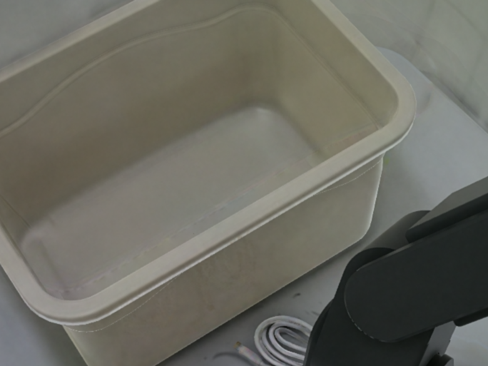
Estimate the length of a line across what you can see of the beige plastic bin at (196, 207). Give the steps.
True size ~ 25.2 cm
Opposite edges: (107, 14), (276, 291)
Apparent size = sqrt((276 - 107)**2 + (291 - 14)**2) = 324 px
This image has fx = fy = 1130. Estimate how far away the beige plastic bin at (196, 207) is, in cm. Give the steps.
Distance = focal length * true size / apparent size = 1130 * 25.2 / 324 = 87.9 cm
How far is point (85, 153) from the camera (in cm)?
94.0
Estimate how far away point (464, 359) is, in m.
0.879
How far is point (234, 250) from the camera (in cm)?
81.2
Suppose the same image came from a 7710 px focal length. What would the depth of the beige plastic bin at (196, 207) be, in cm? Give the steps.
Distance = focal length * true size / apparent size = 7710 * 25.2 / 324 = 599.7 cm
